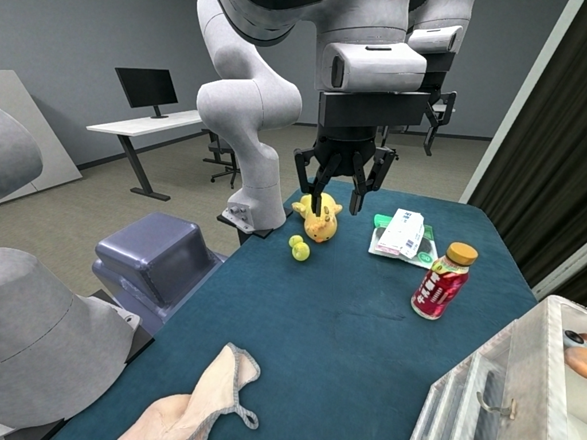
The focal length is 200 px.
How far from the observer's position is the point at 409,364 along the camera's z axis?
0.340 meters

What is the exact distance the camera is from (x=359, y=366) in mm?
338

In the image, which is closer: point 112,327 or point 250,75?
point 112,327

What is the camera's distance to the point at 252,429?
276 mm

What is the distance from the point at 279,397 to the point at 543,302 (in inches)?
13.23

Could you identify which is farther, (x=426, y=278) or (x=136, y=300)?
(x=136, y=300)

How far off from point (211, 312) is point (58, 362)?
8.10 inches

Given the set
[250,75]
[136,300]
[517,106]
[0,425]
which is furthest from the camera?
[517,106]

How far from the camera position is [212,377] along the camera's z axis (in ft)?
0.962

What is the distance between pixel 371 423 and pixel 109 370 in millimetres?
399

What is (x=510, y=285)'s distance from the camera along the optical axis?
47.0 cm

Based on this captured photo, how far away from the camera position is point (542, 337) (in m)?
0.149

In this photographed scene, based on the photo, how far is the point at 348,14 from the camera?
6.71 inches

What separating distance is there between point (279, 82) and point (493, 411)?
59.0 cm

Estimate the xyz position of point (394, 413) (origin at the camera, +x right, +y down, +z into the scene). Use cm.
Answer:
(14.6, 28.1, 29.0)

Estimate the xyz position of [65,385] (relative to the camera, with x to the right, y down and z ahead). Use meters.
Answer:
(-0.305, 0.222, 0.268)

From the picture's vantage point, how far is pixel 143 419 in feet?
0.882
